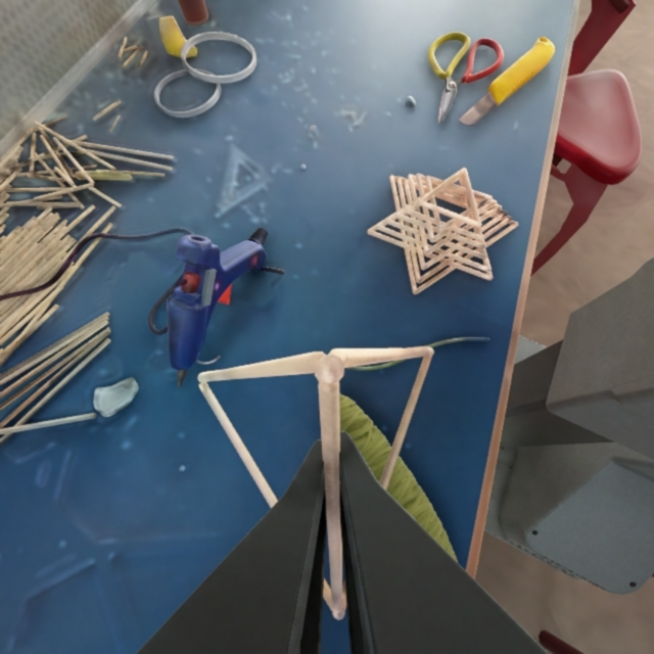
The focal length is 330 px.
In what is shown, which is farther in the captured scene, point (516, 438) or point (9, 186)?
point (516, 438)

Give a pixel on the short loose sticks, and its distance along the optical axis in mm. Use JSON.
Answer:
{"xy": [78, 166], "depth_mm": 371}

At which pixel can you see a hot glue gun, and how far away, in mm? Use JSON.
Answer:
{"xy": [202, 266], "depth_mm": 233}

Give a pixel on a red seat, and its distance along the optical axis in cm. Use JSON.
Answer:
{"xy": [603, 153], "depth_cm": 88.3}

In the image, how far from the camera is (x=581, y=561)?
0.633 m

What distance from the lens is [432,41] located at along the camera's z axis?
0.451 m

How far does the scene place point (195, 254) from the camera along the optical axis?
0.741 ft

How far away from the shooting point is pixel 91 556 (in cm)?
24.4

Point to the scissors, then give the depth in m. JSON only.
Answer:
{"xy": [444, 106], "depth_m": 0.395}

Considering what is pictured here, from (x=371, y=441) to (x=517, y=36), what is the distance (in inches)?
22.40

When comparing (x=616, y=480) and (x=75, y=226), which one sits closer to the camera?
(x=75, y=226)

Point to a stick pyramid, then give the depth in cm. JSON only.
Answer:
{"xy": [339, 358], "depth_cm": 7.5}

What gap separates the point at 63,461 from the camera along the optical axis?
268mm

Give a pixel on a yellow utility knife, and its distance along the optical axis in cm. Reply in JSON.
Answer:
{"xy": [517, 76], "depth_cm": 39.5}

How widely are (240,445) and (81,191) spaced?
0.360m

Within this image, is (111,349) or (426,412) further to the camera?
(111,349)

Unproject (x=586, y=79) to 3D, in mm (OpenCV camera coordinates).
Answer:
(763, -730, 977)

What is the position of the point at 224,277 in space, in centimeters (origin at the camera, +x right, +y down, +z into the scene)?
(-8.2, -4.0, 26.6)

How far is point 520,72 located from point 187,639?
554mm

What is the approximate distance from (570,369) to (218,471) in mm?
439

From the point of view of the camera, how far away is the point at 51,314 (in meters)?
0.314

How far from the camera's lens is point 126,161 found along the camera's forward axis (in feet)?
1.265

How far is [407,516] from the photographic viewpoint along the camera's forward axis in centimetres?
6.0
